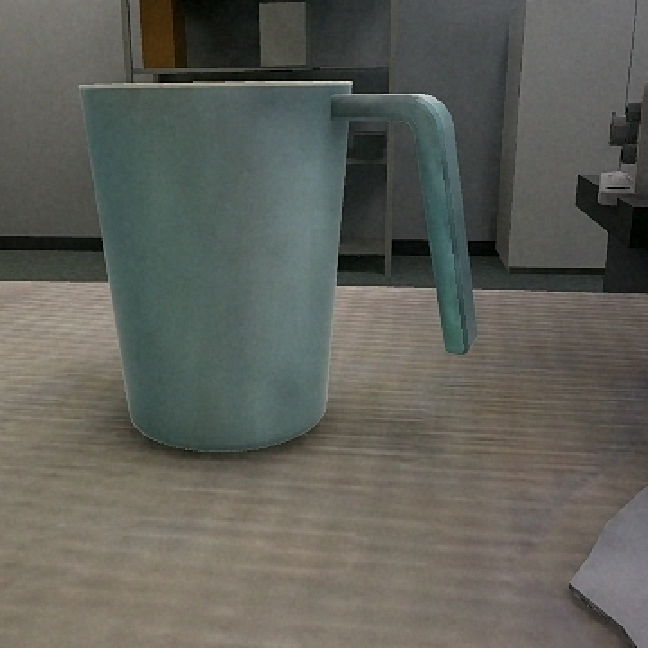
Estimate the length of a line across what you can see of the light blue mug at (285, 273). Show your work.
Actual size ≈ 10.3 cm
Edges: (263, 81), (304, 431)
Size in the image = √((304 − 263)² + (431 − 81)²) = 352 px
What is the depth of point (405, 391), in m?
0.280
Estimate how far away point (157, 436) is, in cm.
23.7
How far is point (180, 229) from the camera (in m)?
0.209
